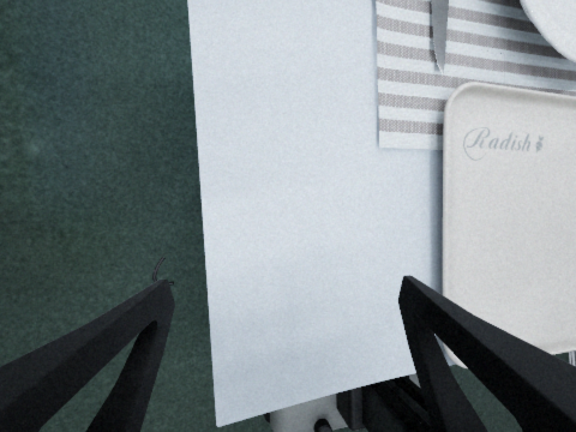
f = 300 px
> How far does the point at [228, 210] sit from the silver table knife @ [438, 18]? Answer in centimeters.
25.7 centimeters
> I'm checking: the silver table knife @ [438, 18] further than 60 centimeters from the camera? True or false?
false
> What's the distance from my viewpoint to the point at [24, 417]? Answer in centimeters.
5.7 centimeters
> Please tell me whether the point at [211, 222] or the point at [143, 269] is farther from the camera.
the point at [143, 269]
